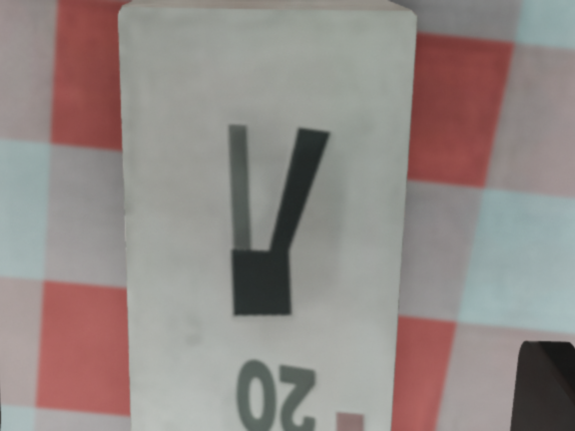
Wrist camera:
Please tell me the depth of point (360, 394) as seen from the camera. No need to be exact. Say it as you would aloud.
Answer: Eight inches.
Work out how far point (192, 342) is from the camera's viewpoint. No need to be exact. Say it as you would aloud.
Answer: Eight inches.
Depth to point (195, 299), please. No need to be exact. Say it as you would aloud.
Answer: Eight inches.
